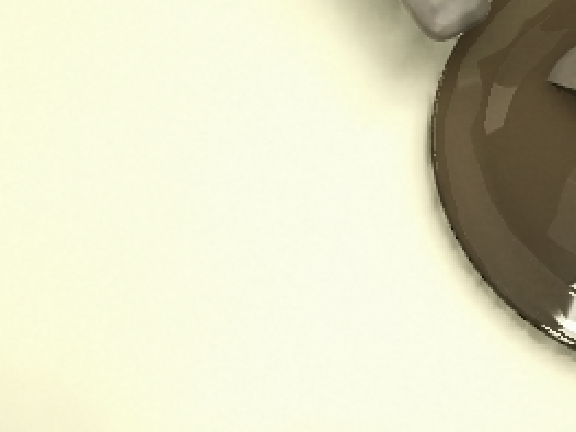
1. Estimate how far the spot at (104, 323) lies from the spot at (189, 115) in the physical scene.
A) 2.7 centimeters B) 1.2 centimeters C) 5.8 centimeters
C
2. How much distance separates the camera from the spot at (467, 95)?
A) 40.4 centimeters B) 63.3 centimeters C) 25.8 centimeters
A
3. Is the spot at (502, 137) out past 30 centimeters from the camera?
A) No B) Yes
B
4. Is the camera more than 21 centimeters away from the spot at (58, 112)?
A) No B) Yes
B
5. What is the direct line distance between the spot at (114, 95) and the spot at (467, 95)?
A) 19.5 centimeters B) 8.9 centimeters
B
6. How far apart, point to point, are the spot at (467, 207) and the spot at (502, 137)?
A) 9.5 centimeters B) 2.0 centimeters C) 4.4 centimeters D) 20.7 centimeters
B
